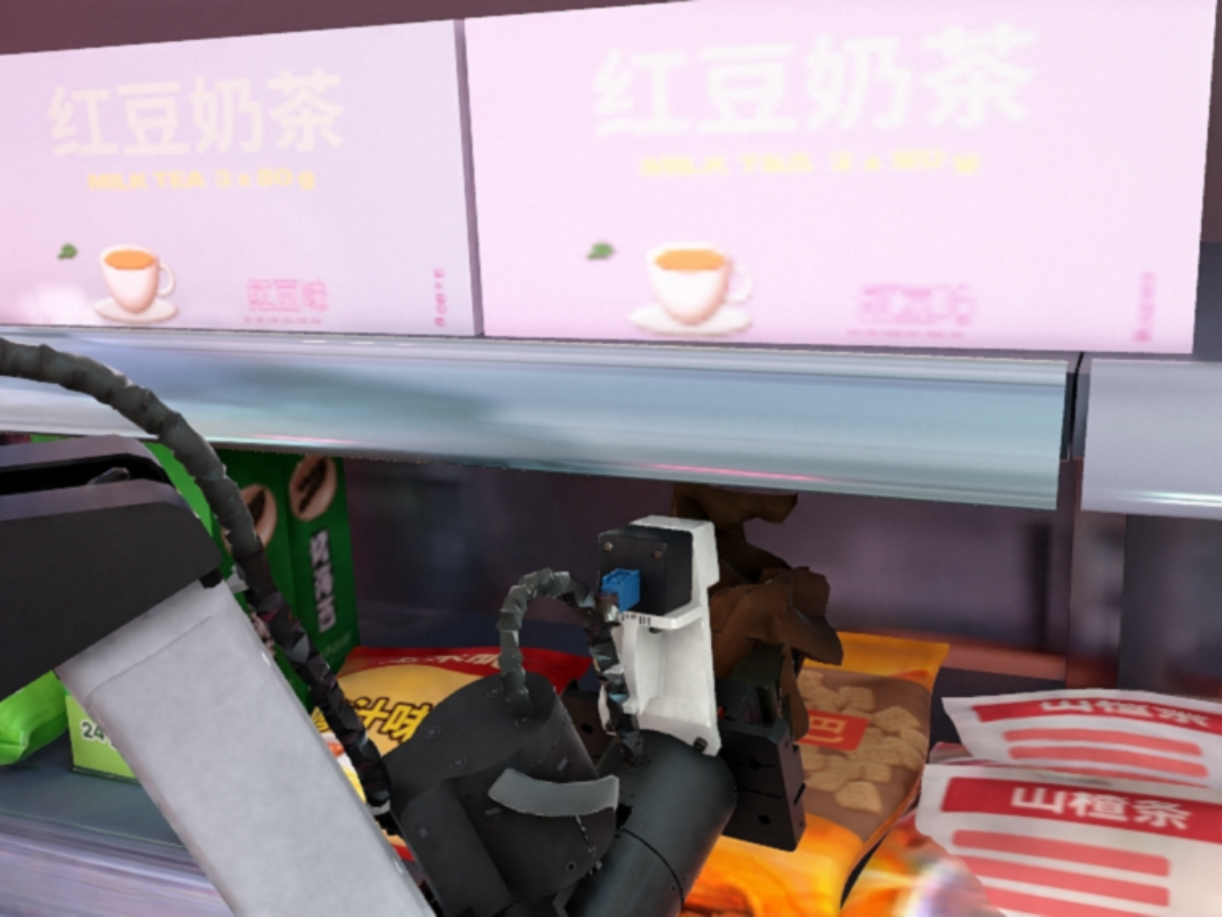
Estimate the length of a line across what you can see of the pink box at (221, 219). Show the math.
Physical size ≈ 13.5 cm
Edge pixels: (208, 38), (230, 329)
Apparent size = √((230 − 208)² + (329 − 38)²) = 292 px
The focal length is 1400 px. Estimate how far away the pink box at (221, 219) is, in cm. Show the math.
Depth = focal length × physical size / apparent size = 1400 × 13.5 / 292 = 64.7 cm
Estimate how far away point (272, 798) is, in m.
0.439
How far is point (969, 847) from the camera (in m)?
0.613
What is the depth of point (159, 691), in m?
0.412
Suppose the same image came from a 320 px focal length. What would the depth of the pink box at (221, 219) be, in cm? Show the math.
Depth = focal length × physical size / apparent size = 320 × 13.5 / 292 = 14.8 cm
